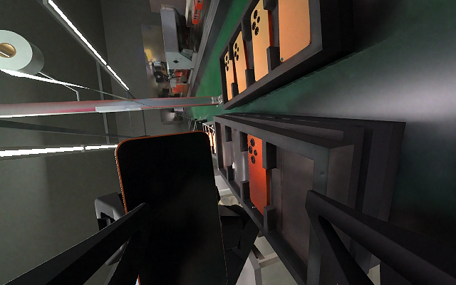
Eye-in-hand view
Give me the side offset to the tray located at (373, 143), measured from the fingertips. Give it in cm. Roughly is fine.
right by 17 centimetres
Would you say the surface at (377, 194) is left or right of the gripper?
right
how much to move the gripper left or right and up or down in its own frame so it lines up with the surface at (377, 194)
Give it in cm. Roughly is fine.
right by 19 centimetres, then down by 7 centimetres
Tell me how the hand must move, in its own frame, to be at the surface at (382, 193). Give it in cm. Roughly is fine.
right by 21 centimetres, then down by 7 centimetres, then forward by 9 centimetres
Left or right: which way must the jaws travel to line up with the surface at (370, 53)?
right
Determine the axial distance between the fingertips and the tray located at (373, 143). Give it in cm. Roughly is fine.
8 centimetres
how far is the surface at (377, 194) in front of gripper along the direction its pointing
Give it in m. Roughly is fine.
0.08 metres
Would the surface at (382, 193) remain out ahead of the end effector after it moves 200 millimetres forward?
no
